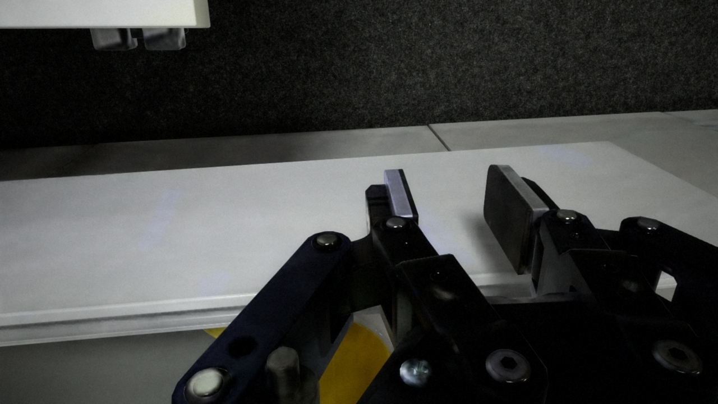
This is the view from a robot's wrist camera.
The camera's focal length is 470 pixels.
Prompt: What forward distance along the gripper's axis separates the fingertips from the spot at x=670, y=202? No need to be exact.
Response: 4 cm

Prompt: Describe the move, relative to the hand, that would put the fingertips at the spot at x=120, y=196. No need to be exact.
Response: 16 cm left; 4 cm down; 9 cm forward

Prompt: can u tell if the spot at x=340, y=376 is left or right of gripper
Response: Left

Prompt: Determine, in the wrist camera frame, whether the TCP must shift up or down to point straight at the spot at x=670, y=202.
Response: Down

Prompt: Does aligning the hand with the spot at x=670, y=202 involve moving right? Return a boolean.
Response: True

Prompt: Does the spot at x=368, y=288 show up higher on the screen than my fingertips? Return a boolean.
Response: False

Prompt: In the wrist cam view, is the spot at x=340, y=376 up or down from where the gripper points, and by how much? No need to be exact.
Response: 15 cm down

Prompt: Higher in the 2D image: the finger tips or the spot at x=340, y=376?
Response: The finger tips

